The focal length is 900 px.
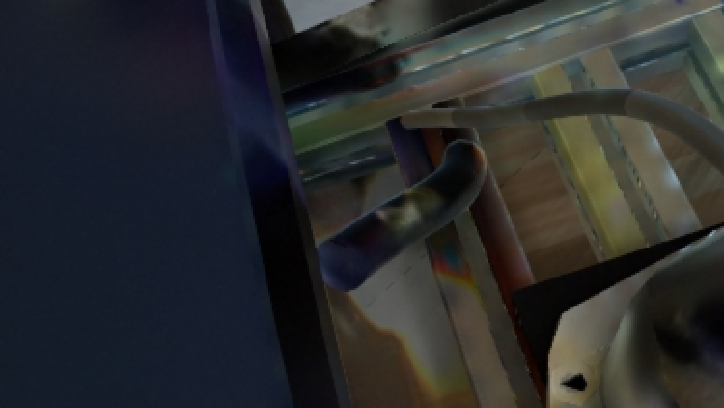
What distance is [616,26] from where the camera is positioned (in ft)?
1.341

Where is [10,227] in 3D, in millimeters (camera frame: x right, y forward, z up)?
(-80, 207, -5)

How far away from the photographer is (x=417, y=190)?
324 millimetres

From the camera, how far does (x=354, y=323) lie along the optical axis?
0.409 metres

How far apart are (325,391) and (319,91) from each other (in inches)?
9.87

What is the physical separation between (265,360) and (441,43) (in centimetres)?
27.6

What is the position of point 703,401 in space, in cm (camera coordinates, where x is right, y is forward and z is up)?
(9.5, 24.4, -5.5)

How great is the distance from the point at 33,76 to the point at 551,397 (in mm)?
201

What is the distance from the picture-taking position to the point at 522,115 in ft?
0.704

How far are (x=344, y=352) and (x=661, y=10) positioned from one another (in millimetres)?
212

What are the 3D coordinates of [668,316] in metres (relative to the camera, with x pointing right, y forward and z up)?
(0.090, 0.260, -0.033)

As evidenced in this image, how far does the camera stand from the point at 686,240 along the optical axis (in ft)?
1.122

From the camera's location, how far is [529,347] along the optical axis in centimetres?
33.8

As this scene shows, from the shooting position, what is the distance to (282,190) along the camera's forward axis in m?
0.225

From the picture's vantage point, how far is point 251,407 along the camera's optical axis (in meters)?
0.172

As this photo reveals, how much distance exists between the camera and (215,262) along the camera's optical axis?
0.189 meters
